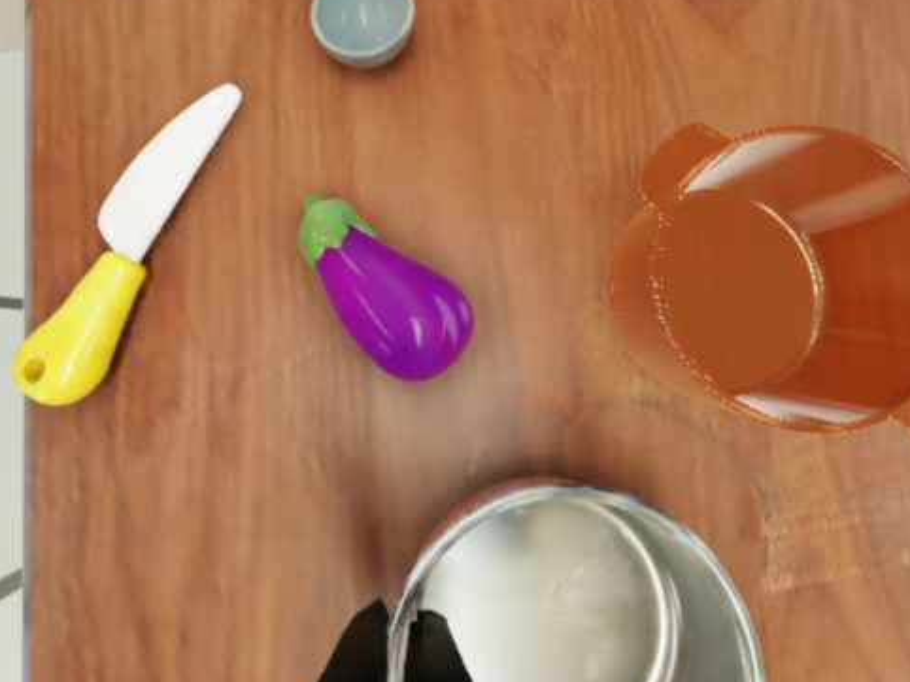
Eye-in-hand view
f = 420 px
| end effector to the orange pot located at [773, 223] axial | 2 cm |
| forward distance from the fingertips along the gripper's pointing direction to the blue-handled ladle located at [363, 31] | 2 cm |
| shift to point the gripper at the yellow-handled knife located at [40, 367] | Left 12 cm and up 8 cm |
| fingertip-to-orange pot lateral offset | Right 14 cm |
